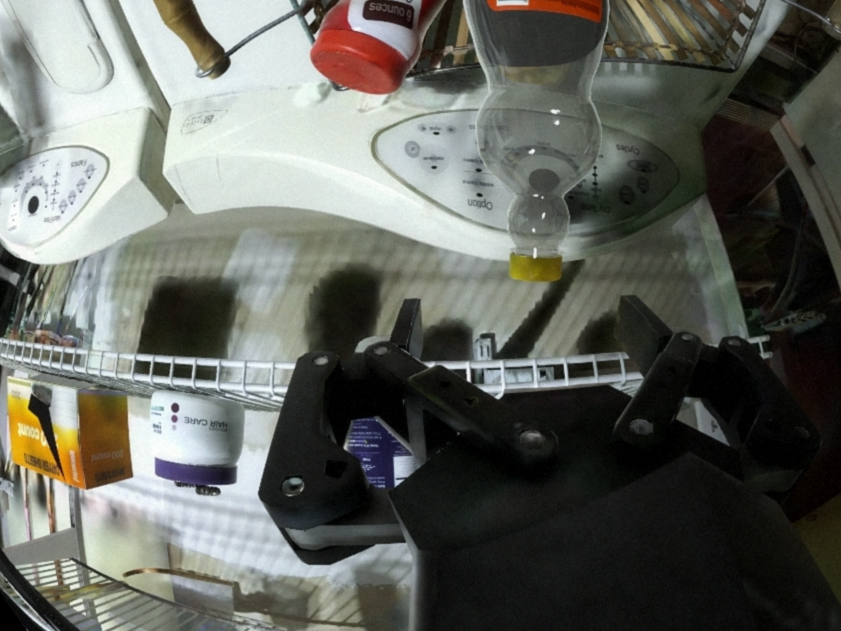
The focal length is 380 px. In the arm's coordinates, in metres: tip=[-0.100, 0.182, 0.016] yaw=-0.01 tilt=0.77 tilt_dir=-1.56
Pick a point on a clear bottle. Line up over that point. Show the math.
Clear bottle: at (557, 38)
Spot straight below the gripper: (500, 144)
Error right in the image ≈ 0.036 m
Error up in the image ≈ 0.044 m
Image right, in the arm's axes = (cos(yaw), sin(yaw)) = (cos(-0.01), sin(-0.01)) = (1.000, -0.010)
Image up, in the arm's axes = (-sin(yaw), cos(yaw)) = (0.010, 1.000)
Move = error right × image right + error up × image up = 0.036 × (1.000, -0.010) + 0.044 × (0.010, 1.000) = (0.036, 0.044) m
New position = tip + move = (-0.100, 0.182) + (0.036, 0.044) = (-0.064, 0.226) m
Distance to move = √(0.036² + 0.044²) = 0.057 m
Lined up before the move (within 0.02 m)? 0.057 ≥ 0.02, so no
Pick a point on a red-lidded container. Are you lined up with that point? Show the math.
Red-lidded container: at (384, 10)
Spot straight below the gripper: (500, 144)
Error right in the image ≈ -0.066 m
Error up in the image ≈ 0.058 m
Image right, in the arm's axes = (cos(yaw), sin(yaw)) = (cos(-0.01), sin(-0.01)) = (1.000, -0.010)
Image up, in the arm's axes = (-sin(yaw), cos(yaw)) = (0.010, 1.000)
Move = error right × image right + error up × image up = -0.066 × (1.000, -0.010) + 0.058 × (0.010, 1.000) = (-0.065, 0.059) m
New position = tip + move = (-0.100, 0.182) + (-0.065, 0.059) = (-0.165, 0.241) m
Distance to move = √((-0.065)² + 0.059²) = 0.088 m
Lined up (within 0.02 m)? 0.088 ≥ 0.02, so no
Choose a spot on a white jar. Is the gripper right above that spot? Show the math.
White jar: at (176, 417)
Spot straight below the gripper: (500, 144)
Error right in the image ≈ -0.281 m
Error up in the image ≈ -0.122 m
Image right, in the arm's axes = (cos(yaw), sin(yaw)) = (cos(-0.01), sin(-0.01)) = (1.000, -0.010)
Image up, in the arm's axes = (-sin(yaw), cos(yaw)) = (0.010, 1.000)
Move = error right × image right + error up × image up = -0.281 × (1.000, -0.010) + (-0.122) × (0.010, 1.000) = (-0.282, -0.119) m
New position = tip + move = (-0.100, 0.182) + (-0.282, -0.119) = (-0.382, 0.063) m
Distance to move = √((-0.282)² + (-0.119)²) = 0.306 m
Lined up (within 0.02 m)? 0.306 ≥ 0.02, so no
